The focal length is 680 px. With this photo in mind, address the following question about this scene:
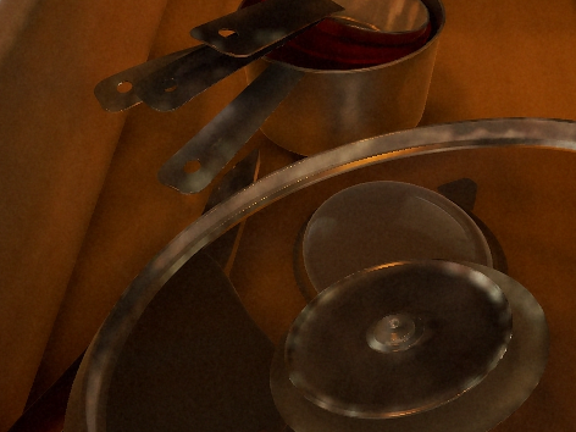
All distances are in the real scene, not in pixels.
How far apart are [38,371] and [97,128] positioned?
0.095 meters

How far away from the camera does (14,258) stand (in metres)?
0.201

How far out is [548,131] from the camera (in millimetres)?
205

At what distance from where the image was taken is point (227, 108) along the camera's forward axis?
240mm

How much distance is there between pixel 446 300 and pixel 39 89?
137 millimetres

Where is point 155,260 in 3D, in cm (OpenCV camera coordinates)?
(-4.1, 1.4, 21.0)

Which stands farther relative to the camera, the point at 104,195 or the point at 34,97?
the point at 104,195

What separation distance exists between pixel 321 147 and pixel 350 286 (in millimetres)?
93

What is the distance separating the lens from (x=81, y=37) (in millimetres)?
243

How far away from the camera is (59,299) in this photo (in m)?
0.238

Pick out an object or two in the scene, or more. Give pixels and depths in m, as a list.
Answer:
- measuring cups (365, 22): 0.313 m

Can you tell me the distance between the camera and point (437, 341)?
0.170 meters

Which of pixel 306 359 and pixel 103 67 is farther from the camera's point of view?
pixel 103 67

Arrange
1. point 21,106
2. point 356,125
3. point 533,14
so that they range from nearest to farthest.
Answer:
point 21,106 → point 356,125 → point 533,14

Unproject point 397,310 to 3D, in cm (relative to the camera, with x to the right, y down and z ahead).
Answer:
(3.0, 2.6, 18.5)

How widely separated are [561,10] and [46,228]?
0.948 feet

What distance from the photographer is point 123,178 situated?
0.279 metres

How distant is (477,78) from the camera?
0.322 meters
